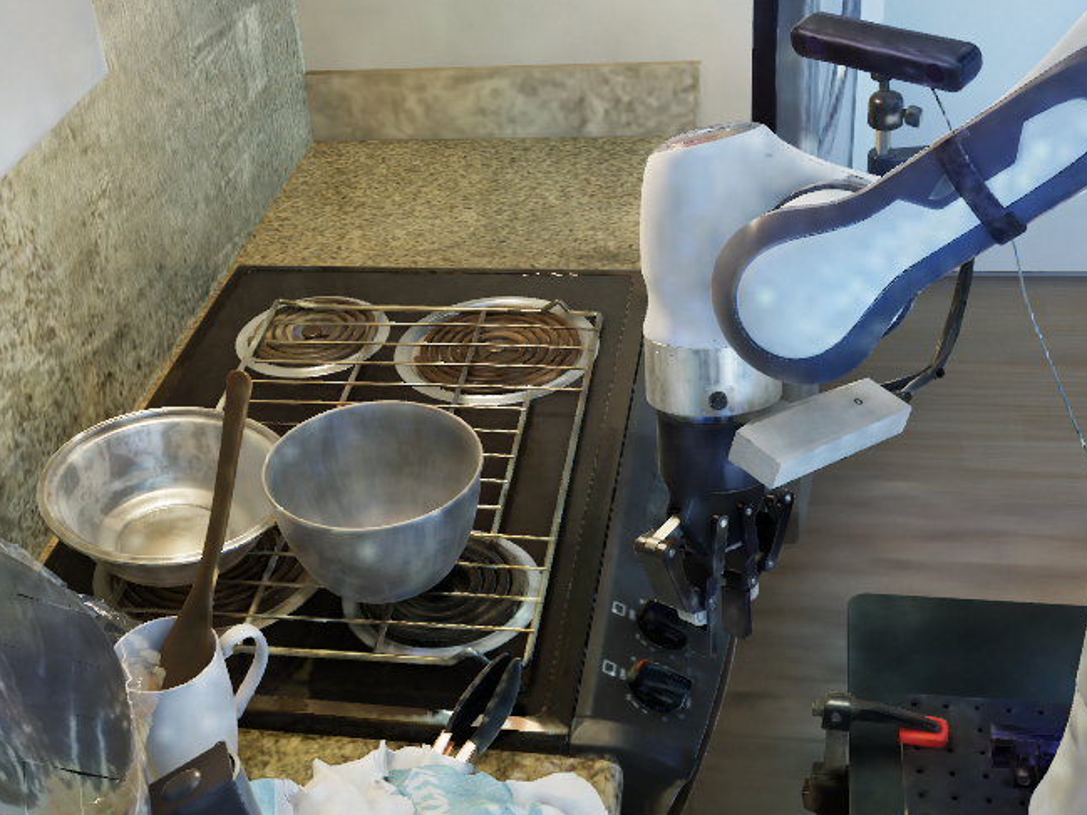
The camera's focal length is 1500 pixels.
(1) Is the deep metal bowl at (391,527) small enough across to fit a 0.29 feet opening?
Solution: no
